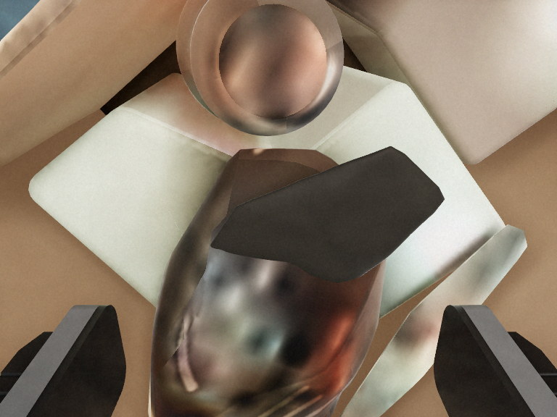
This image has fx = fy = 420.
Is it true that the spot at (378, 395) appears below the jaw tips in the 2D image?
yes

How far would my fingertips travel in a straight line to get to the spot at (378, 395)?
2.0in

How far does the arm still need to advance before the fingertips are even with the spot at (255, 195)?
0.7in

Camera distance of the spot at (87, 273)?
5.1in

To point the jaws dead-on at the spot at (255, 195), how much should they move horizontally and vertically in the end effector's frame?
0.2in left, 1.0in up

